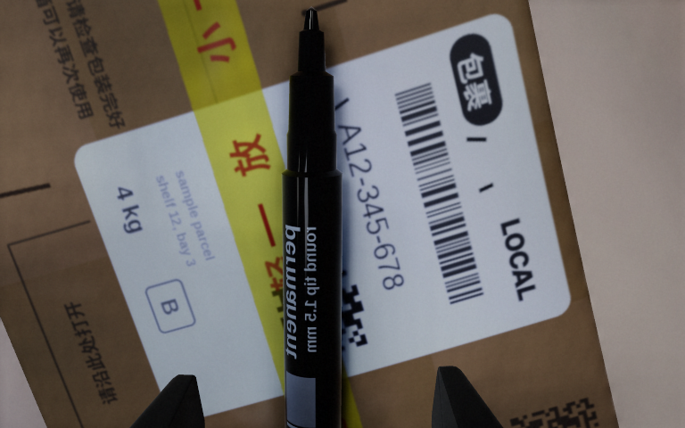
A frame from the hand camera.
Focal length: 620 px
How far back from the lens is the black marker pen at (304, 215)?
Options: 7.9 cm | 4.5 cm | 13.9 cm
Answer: 13.9 cm
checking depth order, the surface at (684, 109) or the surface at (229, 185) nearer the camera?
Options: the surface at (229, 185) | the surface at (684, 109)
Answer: the surface at (229, 185)
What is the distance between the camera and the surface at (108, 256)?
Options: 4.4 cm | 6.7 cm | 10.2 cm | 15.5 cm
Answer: 15.5 cm
